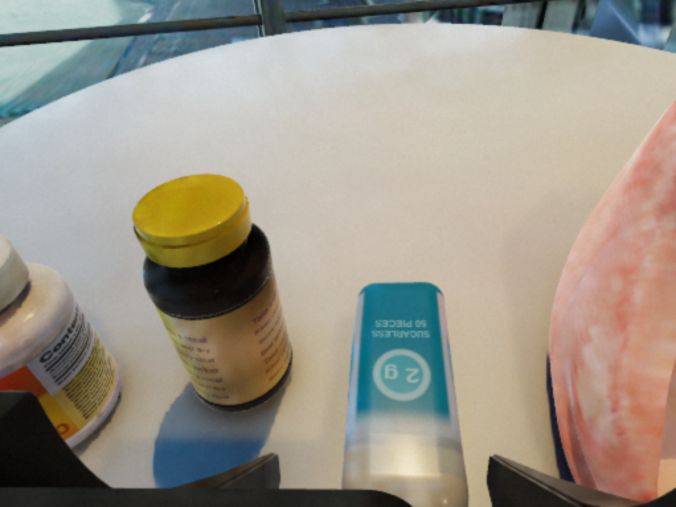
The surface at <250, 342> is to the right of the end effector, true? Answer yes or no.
no

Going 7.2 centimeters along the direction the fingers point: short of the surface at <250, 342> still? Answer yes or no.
no

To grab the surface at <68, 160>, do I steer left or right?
left

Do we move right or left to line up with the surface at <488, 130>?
right

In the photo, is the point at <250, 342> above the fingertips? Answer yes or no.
yes

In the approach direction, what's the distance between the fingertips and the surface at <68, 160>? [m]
0.28 meters

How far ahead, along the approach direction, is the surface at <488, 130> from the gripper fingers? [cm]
33 centimeters

